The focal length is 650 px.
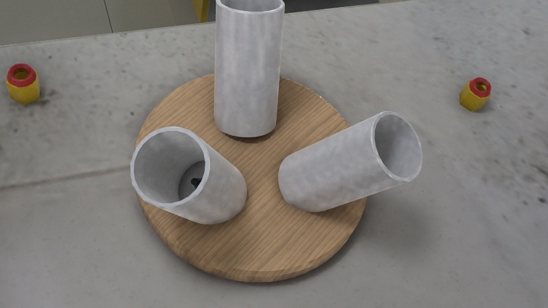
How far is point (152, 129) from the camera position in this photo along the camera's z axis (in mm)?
521

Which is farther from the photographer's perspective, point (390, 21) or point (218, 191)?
point (390, 21)

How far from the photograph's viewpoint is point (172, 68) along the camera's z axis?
57.8 centimetres

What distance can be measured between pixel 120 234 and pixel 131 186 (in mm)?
41

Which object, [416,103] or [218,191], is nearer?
[218,191]

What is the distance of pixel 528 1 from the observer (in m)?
0.717

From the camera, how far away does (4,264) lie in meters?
0.463

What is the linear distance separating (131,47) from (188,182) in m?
0.157

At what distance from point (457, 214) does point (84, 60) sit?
34.5 cm

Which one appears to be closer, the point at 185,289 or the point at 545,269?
the point at 185,289

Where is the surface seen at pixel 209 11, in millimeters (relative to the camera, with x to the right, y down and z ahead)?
(-160, -356, 1636)

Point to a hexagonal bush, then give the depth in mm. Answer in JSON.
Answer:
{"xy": [473, 100], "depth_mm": 605}

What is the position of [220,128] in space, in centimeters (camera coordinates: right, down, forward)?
(-4.3, -2.0, 53.0)

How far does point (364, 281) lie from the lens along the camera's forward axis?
1.658ft

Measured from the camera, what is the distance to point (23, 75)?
20.78 inches

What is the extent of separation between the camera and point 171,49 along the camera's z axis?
23.15 inches

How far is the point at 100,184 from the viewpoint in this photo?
50.7 centimetres

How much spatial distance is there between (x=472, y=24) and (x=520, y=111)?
0.113 metres
